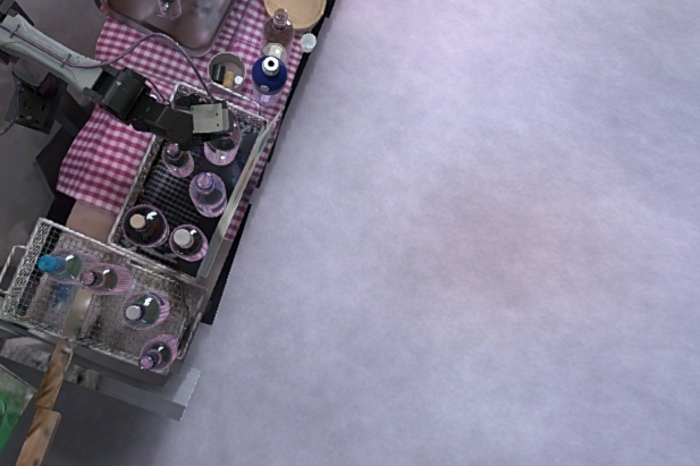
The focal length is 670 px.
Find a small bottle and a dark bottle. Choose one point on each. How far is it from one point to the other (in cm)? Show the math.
Small bottle: pixel (168, 0), depth ≈ 153.4 cm
Dark bottle: pixel (146, 237), depth ≈ 141.3 cm
Difference across the image ≈ 54.8 cm
Depth difference = 153.4 - 141.3 = 12.1 cm
Distance = √(difference across the image² + depth difference²) = √(54.8² + 12.1²) = 56.1 cm
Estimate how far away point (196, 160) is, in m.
1.60
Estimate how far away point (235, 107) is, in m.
1.55
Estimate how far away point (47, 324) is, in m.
1.52
